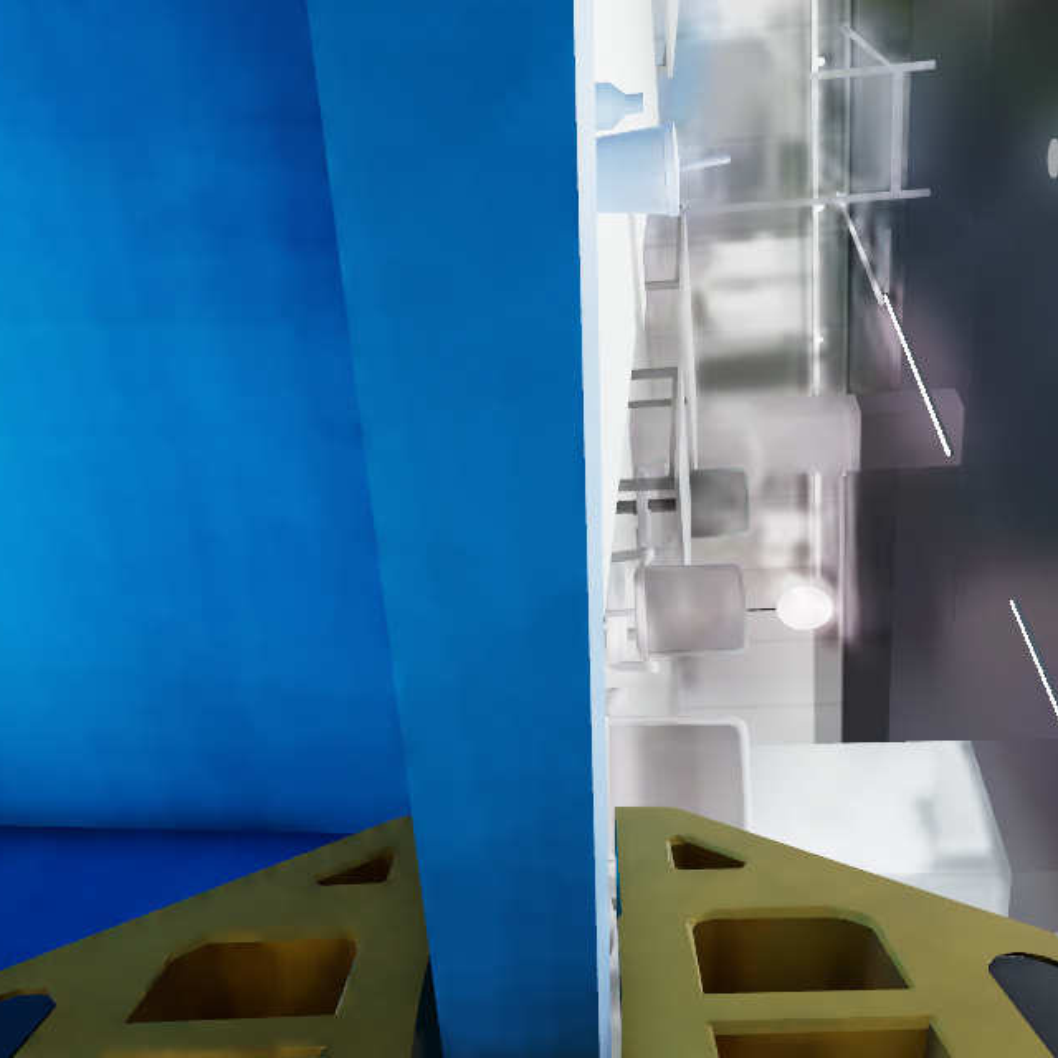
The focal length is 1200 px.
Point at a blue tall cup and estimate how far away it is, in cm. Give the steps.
Position in the image: (630, 169)
Edge pixels: (662, 125), (664, 212)
Apparent span = sqrt((664 - 662)^2 + (212 - 125)^2) = 87 px
Real span: about 8.2 cm
Distance from the camera = focal length * real span / apparent span = 1200 * 8.2 / 87 = 113.1 cm
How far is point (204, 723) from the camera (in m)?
0.223
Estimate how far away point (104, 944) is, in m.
0.070
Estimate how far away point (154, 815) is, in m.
0.236
